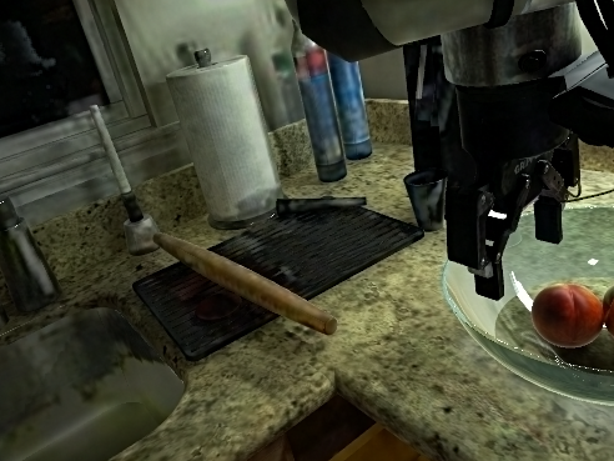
Comparing how far the paper towel roll at column 226, row 166 and the small dark container at column 426, row 186 are from the camera, the nearer is the small dark container.
In the comparison between the spot at column 404, row 180 and the blue cylinder at column 331, row 150, the closer to the camera is the spot at column 404, row 180.
Judging by eye, the bottle at column 15, row 237 is 86.3 centimetres from the camera.
The camera's distance to the spot at column 392, row 56 comes out to 122.6 centimetres.
The camera's distance to the spot at column 290, row 421 comes out to 56.7 centimetres.
Relative to the camera, the spot at column 135, row 251 is deeper than the spot at column 375, row 316 by 33.4 centimetres.
The straight-line distance between the bottle at column 15, row 237 and the paper towel roll at column 226, row 166 is 37.2 centimetres.
